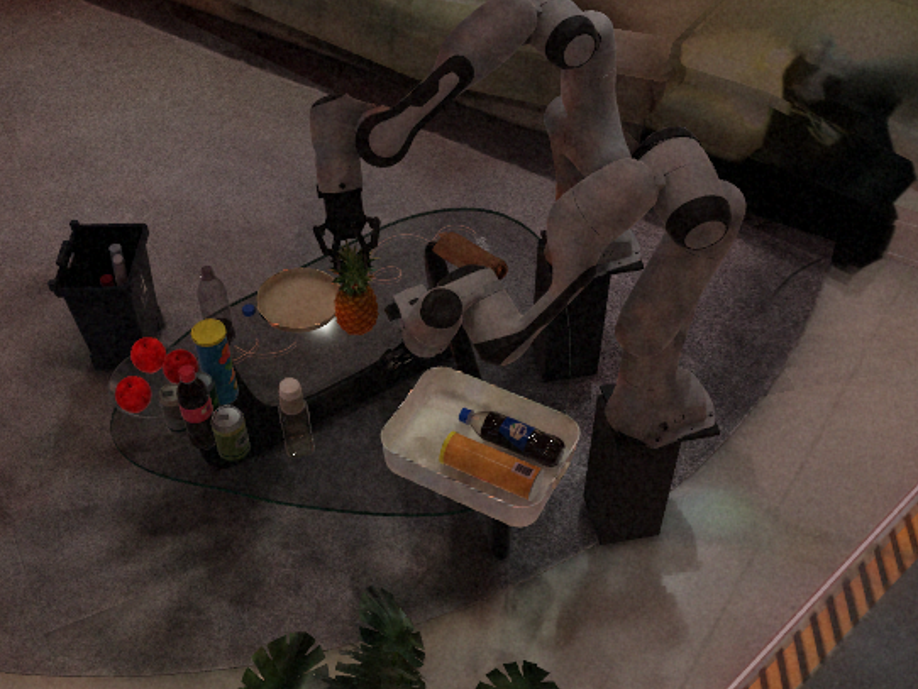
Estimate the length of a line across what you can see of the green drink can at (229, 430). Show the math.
True size ≈ 11.8 cm
Opposite edges: (223, 406), (237, 460)
Apparent size = √((237 - 223)² + (460 - 406)²) = 56 px
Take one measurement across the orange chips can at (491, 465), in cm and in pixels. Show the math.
True size ≈ 19.9 cm
Opposite edges: (447, 446), (540, 486)
Apparent size = √((540 - 447)² + (486 - 446)²) = 101 px
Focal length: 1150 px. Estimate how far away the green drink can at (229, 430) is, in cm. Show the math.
Depth = focal length · true size / apparent size = 1150 · 11.8 / 56 = 242.3 cm
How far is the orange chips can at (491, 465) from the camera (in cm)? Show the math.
Depth = focal length · true size / apparent size = 1150 · 19.9 / 101 = 226.6 cm
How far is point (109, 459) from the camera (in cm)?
289.0
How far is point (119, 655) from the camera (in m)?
2.534
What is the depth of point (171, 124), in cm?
377.5
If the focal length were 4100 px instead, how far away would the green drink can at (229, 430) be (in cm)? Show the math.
Depth = focal length · true size / apparent size = 4100 · 11.8 / 56 = 863.9 cm
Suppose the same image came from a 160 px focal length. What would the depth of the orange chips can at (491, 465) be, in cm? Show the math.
Depth = focal length · true size / apparent size = 160 · 19.9 / 101 = 31.5 cm
